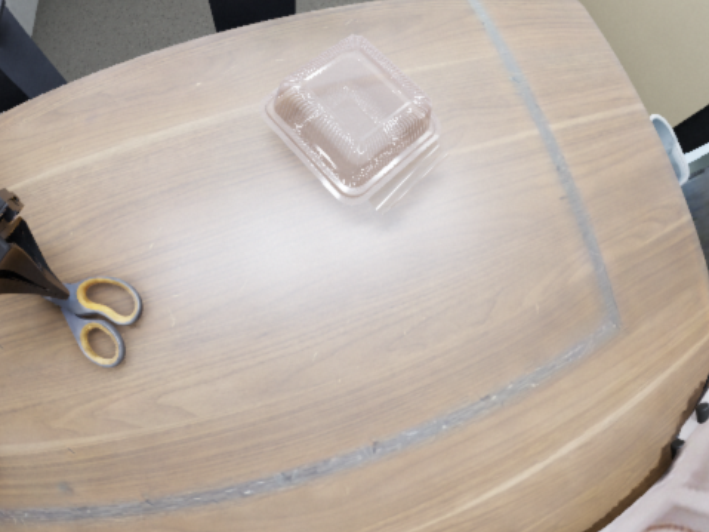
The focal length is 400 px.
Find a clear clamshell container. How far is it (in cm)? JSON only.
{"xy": [332, 104], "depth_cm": 31.1}
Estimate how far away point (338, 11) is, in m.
0.44
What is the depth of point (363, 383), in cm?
33.4
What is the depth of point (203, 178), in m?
0.38
